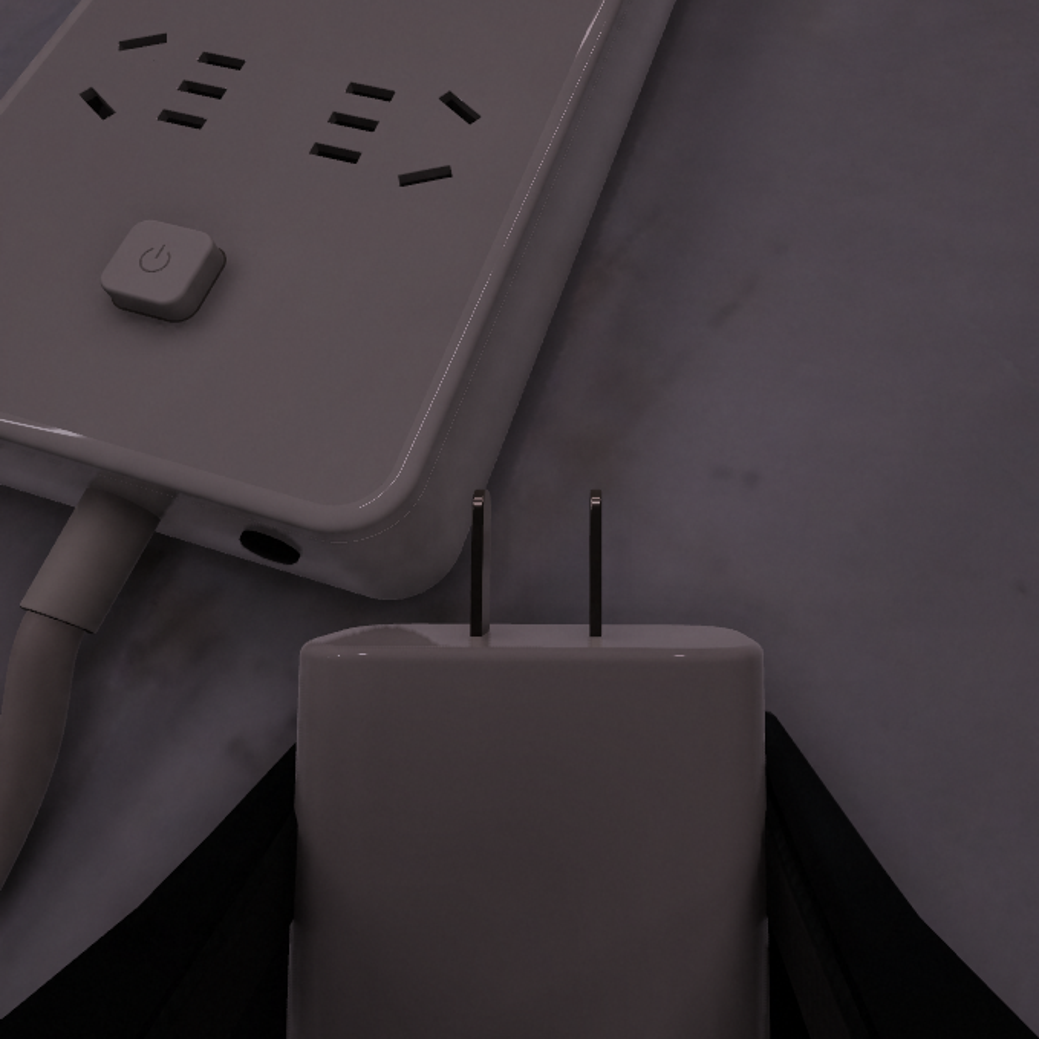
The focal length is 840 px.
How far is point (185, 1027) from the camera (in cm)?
6.0
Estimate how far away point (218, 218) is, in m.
0.117
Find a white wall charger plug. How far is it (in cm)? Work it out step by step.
Pixel: (550, 854)
Edges: (295, 775), (764, 775)
Apparent size = 764 - 295 = 469 px
Real size ≈ 4.4 cm
Distance = focal length * real size / apparent size = 840 * 4.4 / 469 = 7.9 cm
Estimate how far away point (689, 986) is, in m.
0.076
